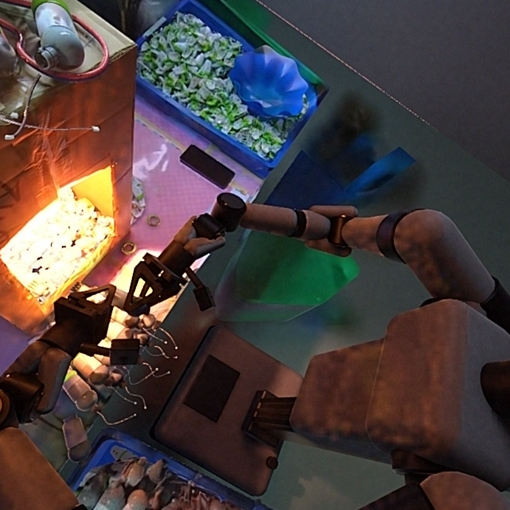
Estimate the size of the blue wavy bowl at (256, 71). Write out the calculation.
Physical span ~ 22.5 cm
Opposite edges: (251, 50), (287, 116)
Span in the image = sqrt((287 - 251)**2 + (116 - 50)**2) = 75 px
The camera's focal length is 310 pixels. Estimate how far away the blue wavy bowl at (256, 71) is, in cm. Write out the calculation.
Depth = focal length * physical span / span in the image = 310 * 22.5 / 75 = 93.0 cm
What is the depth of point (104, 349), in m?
0.474
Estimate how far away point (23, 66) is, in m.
0.323
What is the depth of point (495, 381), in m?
0.334
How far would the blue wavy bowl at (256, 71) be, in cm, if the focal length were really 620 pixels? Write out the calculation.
Depth = focal length * physical span / span in the image = 620 * 22.5 / 75 = 186.0 cm
